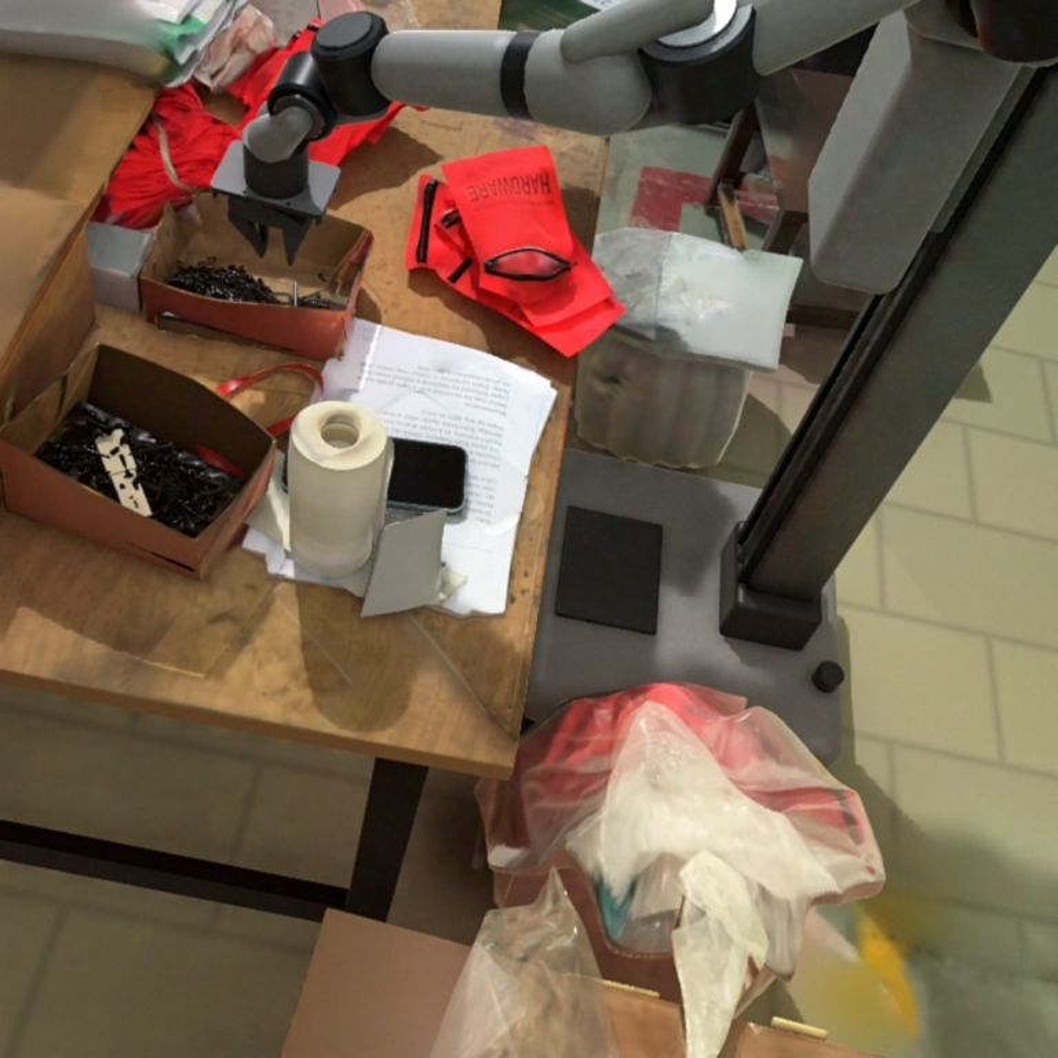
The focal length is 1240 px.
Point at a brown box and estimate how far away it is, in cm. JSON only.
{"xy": [387, 987], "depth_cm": 121.7}
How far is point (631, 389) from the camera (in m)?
2.005
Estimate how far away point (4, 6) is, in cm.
116.3
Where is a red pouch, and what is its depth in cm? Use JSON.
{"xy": [535, 237], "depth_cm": 129.8}
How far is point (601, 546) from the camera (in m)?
1.845
